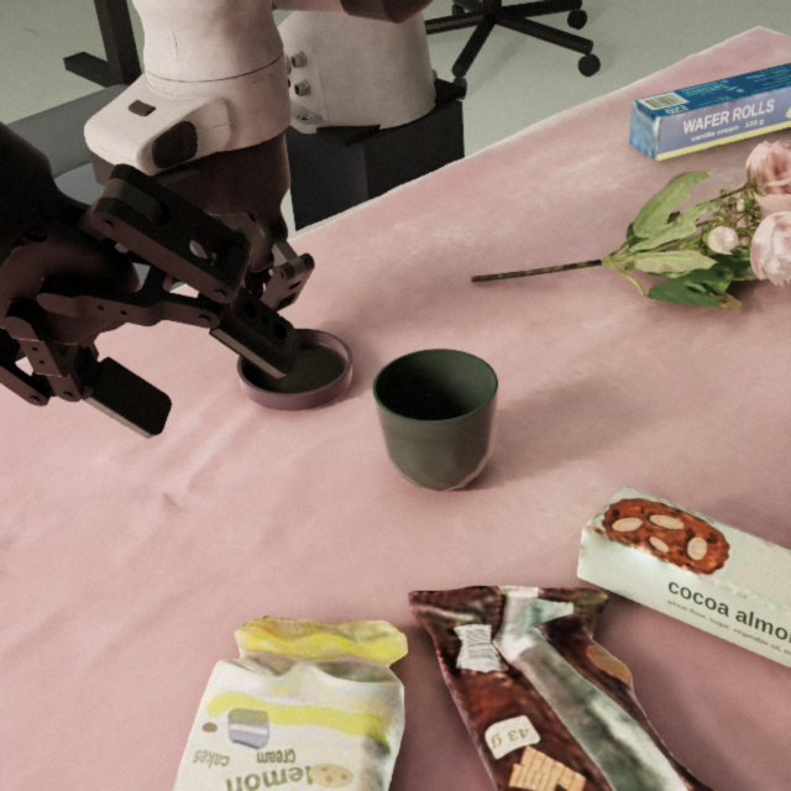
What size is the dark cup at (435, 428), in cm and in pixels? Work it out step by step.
Real size ≈ 9.2 cm
Opposite edges: (435, 348), (435, 491)
Apparent size = 491 − 348 = 143 px
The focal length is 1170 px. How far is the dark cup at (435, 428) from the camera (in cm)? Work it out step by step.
Distance from the camera = focal length × real size ÷ apparent size = 1170 × 9.2 ÷ 143 = 75.3 cm
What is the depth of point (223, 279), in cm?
42.6
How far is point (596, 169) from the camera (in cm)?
109.0
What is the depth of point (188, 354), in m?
0.891
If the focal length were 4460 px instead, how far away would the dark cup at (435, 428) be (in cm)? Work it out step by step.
Distance from the camera = focal length × real size ÷ apparent size = 4460 × 9.2 ÷ 143 = 286.9 cm
